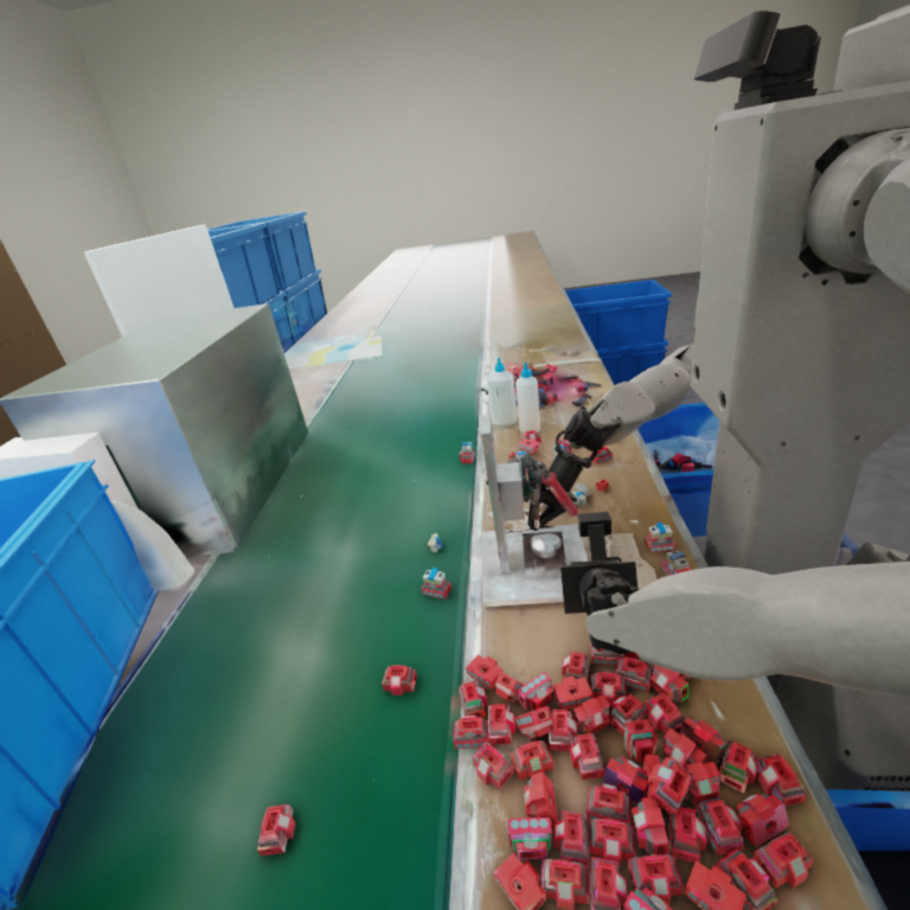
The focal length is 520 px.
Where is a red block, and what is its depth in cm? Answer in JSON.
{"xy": [531, 834], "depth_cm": 57.5}
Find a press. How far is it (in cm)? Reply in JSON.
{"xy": [501, 587], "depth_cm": 93.8}
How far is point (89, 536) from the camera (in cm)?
90.6
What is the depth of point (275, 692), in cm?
83.4
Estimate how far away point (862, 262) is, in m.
0.626
